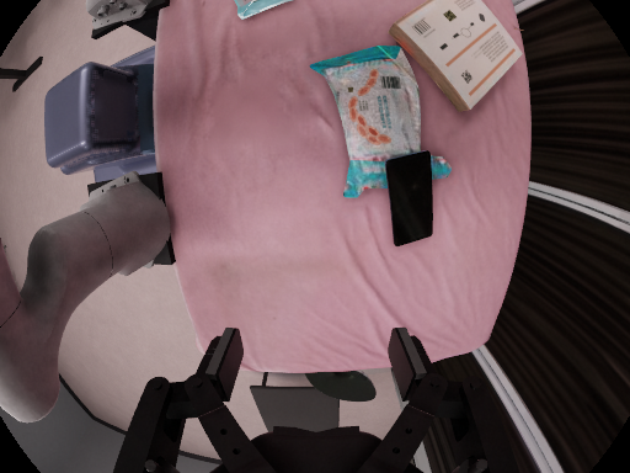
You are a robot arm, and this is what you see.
> Is the surface at (581, 330) more distant from the camera than 0.3 m? Reply YES or NO.
YES.
> What is the distance between the camera and the black smartphone at (402, 198)? Use a full sentence.
Measured from the camera, the black smartphone at (402, 198) is 0.367 m away.
> is the surface at (423, 405) closer than 0.17 m to the camera
Reply YES or NO.
YES.
> distance camera the surface at (188, 115)
Use a full sentence.
The surface at (188, 115) is at a depth of 0.339 m.
> The surface at (145, 10) to the black smartphone at (402, 198), how far? Use a full sentence.
Measured in 3D, the distance from the surface at (145, 10) to the black smartphone at (402, 198) is 0.589 m.
> depth check: the surface at (92, 76) vs the surface at (91, 262), which is farther
Use a full sentence.
Between the surface at (92, 76) and the surface at (91, 262), the more distant from the lens is the surface at (92, 76).
> What depth does the camera see the surface at (580, 269) at? Use a full sentence.
From the lens, the surface at (580, 269) is about 0.440 m away.
> I'd like to know the distance between the surface at (92, 76) and the surface at (423, 405). Use a full sentence.
A string stretched from the surface at (92, 76) to the surface at (423, 405) would measure 0.660 m.
